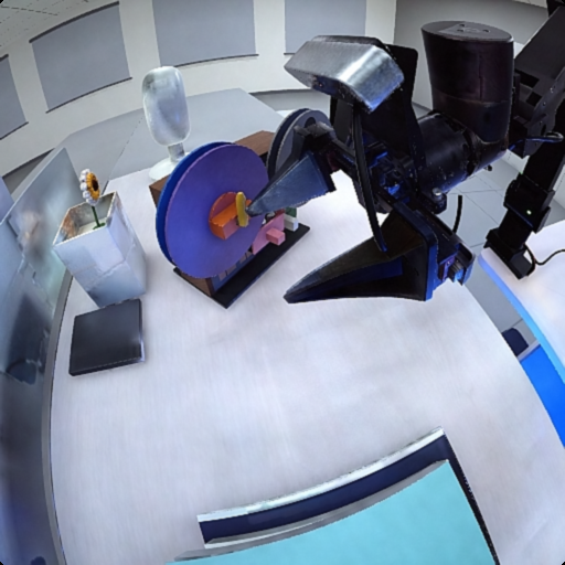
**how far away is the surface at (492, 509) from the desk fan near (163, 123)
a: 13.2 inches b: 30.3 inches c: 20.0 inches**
b

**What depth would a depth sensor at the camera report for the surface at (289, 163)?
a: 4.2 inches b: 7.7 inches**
b

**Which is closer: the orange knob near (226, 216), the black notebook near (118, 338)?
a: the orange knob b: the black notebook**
a

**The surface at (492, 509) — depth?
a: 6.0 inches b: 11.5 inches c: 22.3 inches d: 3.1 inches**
a

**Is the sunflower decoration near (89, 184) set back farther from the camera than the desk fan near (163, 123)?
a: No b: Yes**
a

